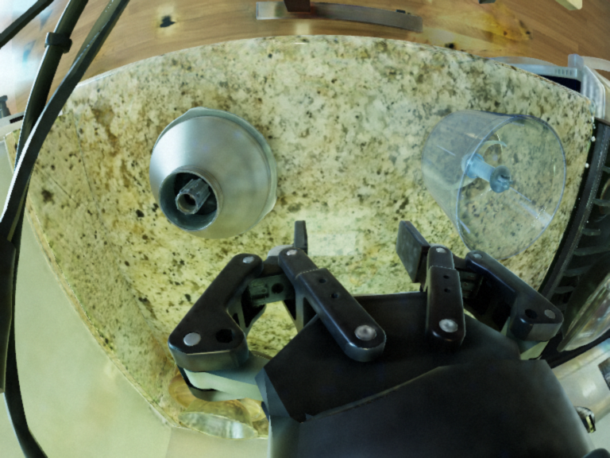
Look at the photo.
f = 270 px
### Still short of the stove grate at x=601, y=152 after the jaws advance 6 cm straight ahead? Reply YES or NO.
YES

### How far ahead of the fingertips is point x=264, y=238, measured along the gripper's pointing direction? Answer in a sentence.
The remaining forward travel before the fingers are even with point x=264, y=238 is 13.8 cm.

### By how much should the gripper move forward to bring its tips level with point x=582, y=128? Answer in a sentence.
Projected onto the approach axis, the distance from the fingertips to point x=582, y=128 comes to 12.6 cm.

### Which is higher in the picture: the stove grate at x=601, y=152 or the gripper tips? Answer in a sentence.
The stove grate at x=601, y=152 is higher in the picture.

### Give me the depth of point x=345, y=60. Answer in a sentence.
The distance from the camera to point x=345, y=60 comes out to 22.6 cm.

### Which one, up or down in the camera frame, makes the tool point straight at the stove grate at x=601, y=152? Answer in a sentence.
In the gripper's camera frame, the direction toward the stove grate at x=601, y=152 is up.

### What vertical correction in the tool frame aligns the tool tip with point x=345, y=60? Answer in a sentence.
Viewed through the wrist-mounted camera, point x=345, y=60 is displaced vertically from the gripper's boresight by 12.5 cm up.

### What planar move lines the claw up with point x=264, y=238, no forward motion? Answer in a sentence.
Depth aside, aligning with point x=264, y=238 needs a move of 7.9 cm left and 7.3 cm down.

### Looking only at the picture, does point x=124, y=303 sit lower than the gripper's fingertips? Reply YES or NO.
YES.

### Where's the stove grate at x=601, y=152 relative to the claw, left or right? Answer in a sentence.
With the gripper as reference, the stove grate at x=601, y=152 sits to the right.

